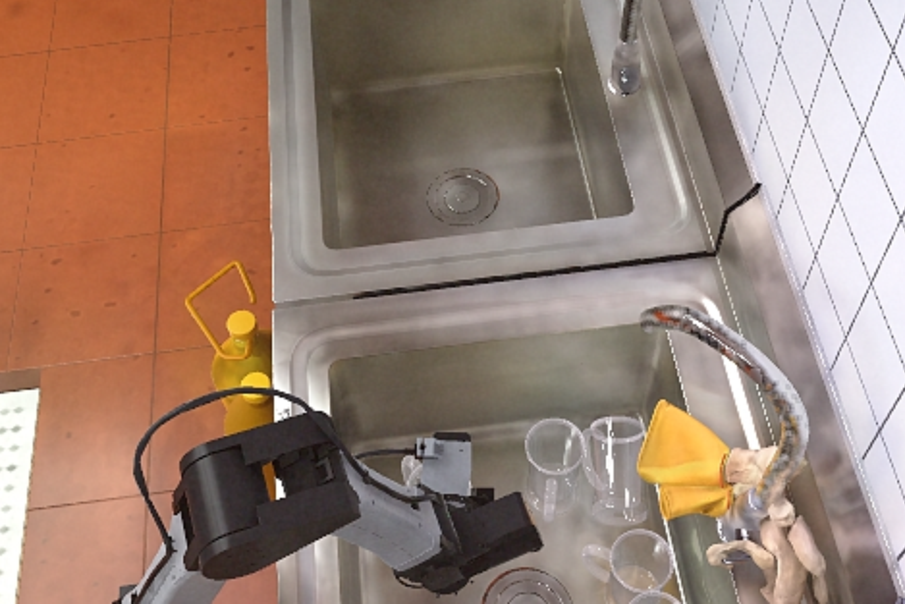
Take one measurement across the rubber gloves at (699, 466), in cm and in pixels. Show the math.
Real size: about 10.0 cm
Opposite edges: (679, 516), (713, 434)
Size in pixels = sqrt((713 - 679)^2 + (516 - 434)^2) = 89 px
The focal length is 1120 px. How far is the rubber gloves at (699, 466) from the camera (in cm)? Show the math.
Distance = focal length * real size / size in pixels = 1120 * 10.0 / 89 = 125.8 cm
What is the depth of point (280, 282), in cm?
140.9
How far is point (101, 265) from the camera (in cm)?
242.0
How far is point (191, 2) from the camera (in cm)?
288.6
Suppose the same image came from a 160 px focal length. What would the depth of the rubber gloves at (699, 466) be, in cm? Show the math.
Distance = focal length * real size / size in pixels = 160 * 10.0 / 89 = 18.0 cm
